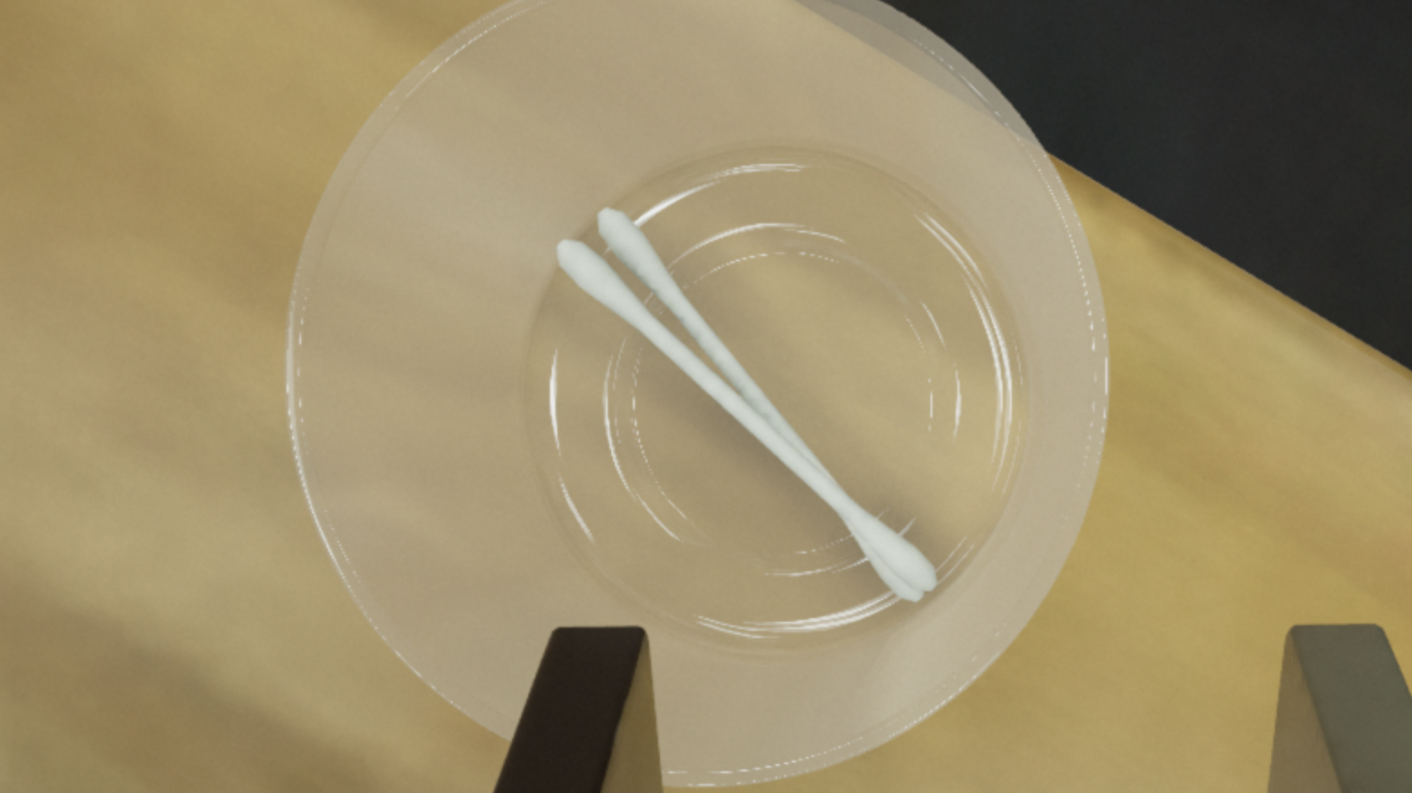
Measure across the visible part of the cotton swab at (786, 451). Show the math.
Actual size ≈ 7.6 cm
Endpoints: (560, 243), (934, 588)
Apparent size = √((934 − 560)² + (588 − 243)²) = 509 px
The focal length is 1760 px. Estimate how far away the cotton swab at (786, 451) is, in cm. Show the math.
Distance from the camera = focal length × actual size / apparent size = 1760 × 7.6 / 509 = 26.3 cm
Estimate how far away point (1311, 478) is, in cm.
28.3
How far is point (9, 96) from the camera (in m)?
0.284
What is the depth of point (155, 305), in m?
0.285
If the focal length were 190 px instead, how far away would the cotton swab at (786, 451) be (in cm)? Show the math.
Distance from the camera = focal length × actual size / apparent size = 190 × 7.6 / 509 = 2.8 cm
